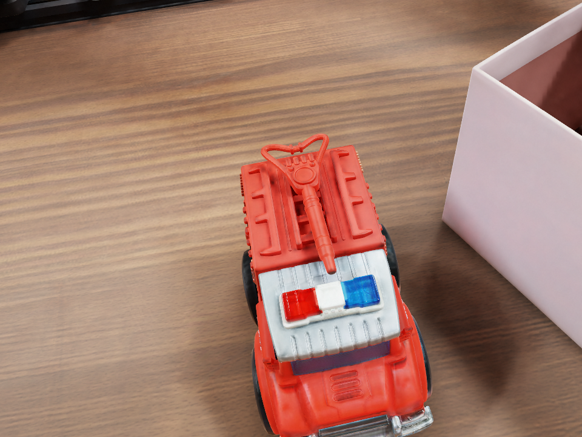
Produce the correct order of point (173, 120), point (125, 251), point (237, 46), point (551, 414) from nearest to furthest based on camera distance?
point (551, 414) < point (125, 251) < point (173, 120) < point (237, 46)

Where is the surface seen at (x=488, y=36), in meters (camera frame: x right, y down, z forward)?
(0.130, -0.120, 0.311)

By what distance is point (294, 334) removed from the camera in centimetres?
14.1

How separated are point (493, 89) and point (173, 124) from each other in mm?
198

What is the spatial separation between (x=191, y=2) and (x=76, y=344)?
0.265 meters

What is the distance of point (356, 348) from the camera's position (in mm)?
140

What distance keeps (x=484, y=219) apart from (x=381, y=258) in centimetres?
7.5

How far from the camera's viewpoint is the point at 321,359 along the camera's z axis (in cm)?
14.3

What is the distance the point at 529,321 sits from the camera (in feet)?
0.656

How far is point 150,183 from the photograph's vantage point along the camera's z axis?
0.273 metres

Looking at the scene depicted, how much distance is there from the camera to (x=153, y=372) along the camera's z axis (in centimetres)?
21.0

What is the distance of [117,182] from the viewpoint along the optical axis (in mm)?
277

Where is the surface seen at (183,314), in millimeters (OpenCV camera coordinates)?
(-48, 43, 224)

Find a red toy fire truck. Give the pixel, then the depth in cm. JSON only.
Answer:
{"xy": [346, 322], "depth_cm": 14.1}

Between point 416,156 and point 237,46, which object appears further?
point 237,46

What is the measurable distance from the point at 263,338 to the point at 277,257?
1.12 inches

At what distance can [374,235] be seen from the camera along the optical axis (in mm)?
156

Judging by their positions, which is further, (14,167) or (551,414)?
(14,167)
